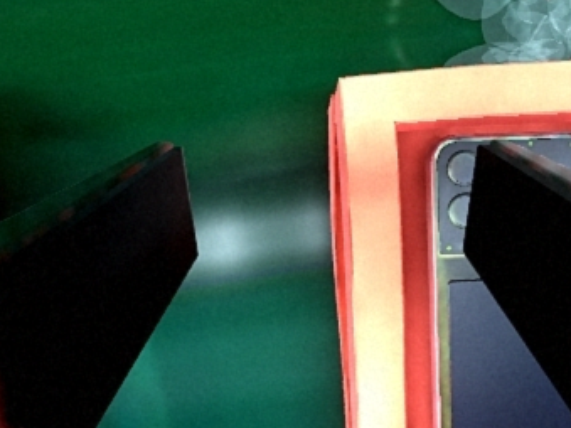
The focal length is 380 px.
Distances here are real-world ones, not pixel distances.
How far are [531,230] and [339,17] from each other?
0.176 m

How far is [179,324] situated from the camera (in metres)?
0.219

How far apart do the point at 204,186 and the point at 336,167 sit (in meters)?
0.075

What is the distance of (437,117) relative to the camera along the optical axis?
0.150 metres

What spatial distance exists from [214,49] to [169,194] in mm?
149

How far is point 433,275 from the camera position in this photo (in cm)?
15.9

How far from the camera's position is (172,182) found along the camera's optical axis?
3.31 inches

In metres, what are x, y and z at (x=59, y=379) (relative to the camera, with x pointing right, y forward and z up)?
(-0.027, 0.051, -0.020)

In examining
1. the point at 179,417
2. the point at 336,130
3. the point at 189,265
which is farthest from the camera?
the point at 179,417

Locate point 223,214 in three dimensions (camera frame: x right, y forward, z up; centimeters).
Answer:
(-3.2, 21.2, 0.0)

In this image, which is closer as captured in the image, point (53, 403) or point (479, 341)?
point (53, 403)

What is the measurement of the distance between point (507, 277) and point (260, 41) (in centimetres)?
17.8

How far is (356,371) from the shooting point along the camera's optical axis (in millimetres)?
161

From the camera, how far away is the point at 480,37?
19.5 cm

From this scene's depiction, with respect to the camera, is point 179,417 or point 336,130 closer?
point 336,130

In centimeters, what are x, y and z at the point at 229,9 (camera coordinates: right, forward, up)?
(-2.8, 20.3, 10.8)

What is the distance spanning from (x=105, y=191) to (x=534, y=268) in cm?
7.1

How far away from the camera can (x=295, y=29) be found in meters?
0.202

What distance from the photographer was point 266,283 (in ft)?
0.702

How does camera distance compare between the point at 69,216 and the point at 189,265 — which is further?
the point at 189,265

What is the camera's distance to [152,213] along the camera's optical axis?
0.245 feet

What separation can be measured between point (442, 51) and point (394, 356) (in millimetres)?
158

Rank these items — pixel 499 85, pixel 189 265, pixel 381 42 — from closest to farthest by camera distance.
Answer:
pixel 189 265 → pixel 499 85 → pixel 381 42
